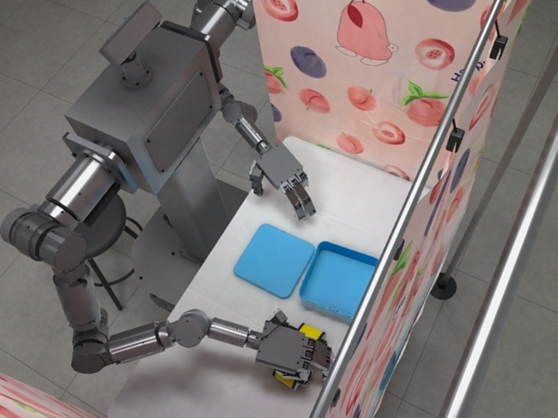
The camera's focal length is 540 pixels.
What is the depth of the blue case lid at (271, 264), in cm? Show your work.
Real size ~ 18.9 cm
Edges: (259, 288), (288, 233)
Size in the image = sqrt((288 - 259)**2 + (288 - 233)**2) = 62 px
Depth = focal length * real size / size in the image = 540 * 18.9 / 62 = 164.6 cm
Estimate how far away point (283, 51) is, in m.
1.43
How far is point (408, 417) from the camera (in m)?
2.02
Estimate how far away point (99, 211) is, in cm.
121.1
